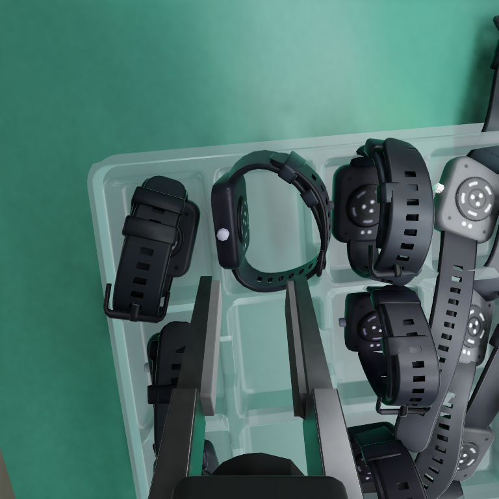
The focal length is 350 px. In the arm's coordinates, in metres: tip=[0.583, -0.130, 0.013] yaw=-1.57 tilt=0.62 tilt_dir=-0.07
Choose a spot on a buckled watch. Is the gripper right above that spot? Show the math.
Buckled watch: pixel (308, 185)
Spot straight below the gripper: (245, 258)
Error right in the picture ≈ 0.026 m
Error up in the picture ≈ 0.040 m
Picture right, in the arm's axes = (cos(yaw), sin(yaw)) = (cos(-1.57), sin(-1.57)) = (0.001, -1.000)
Picture up, in the arm's axes = (-sin(yaw), cos(yaw)) = (1.000, 0.001)
Move = error right × picture right + error up × picture up = 0.026 × (0.001, -1.000) + 0.040 × (1.000, 0.001) = (0.040, -0.026) m
New position = tip + move = (0.583, -0.130) + (0.040, -0.026) = (0.623, -0.156) m
Distance to move = √(0.040² + (-0.026)²) = 0.048 m
Lined up (within 0.02 m)? 0.048 ≥ 0.02, so no
